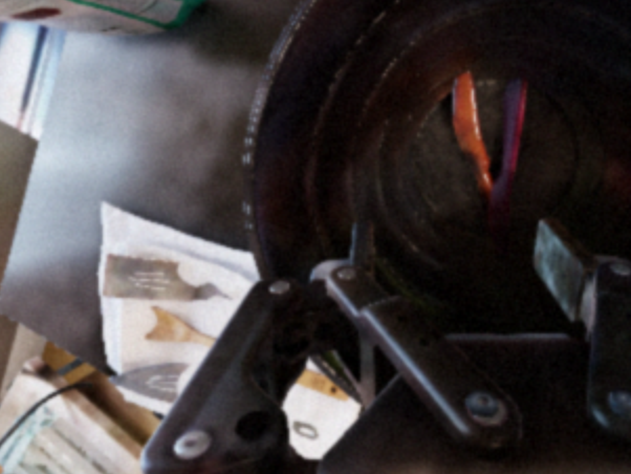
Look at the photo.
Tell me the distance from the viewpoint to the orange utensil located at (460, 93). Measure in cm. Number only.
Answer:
38.2
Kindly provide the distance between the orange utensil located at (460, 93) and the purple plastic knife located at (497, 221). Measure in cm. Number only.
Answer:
13.0
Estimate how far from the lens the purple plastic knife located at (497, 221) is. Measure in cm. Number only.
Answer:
39.6
